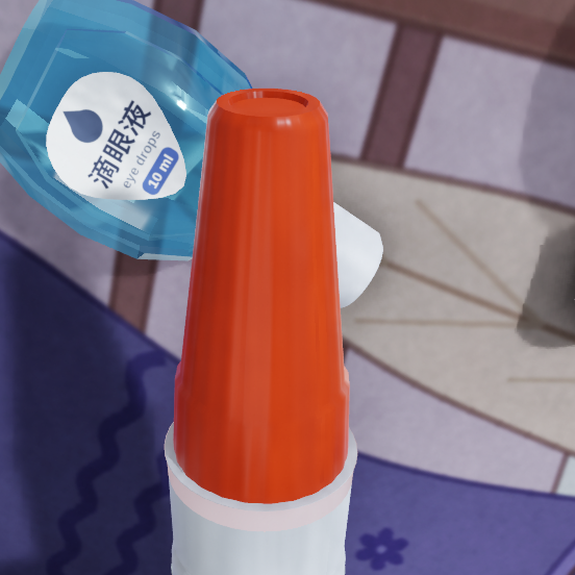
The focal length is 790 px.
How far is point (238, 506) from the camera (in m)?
0.08
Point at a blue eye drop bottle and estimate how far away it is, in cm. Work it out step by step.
Position in the image: (120, 168)
Edge pixels: (69, 225), (161, 13)
Size in the image = sqrt((161 - 69)**2 + (225 - 13)**2) = 231 px
Physical size ~ 2.9 cm
Depth = focal length * physical size / size in the image = 790 * 2.9 / 231 = 9.9 cm
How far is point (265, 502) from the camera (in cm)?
7.8
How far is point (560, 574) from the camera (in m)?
0.15
